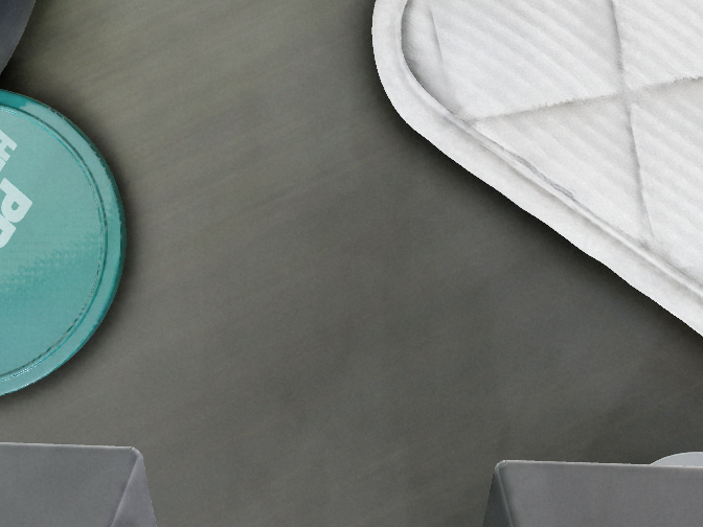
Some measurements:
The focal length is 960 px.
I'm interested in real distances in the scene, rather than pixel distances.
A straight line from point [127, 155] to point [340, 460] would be 10.6 centimetres long.
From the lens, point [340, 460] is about 27.0 centimetres away.
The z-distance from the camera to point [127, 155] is 27.3 centimetres.
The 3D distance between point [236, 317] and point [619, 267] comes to 10.5 centimetres.
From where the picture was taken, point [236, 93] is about 27.4 centimetres away.
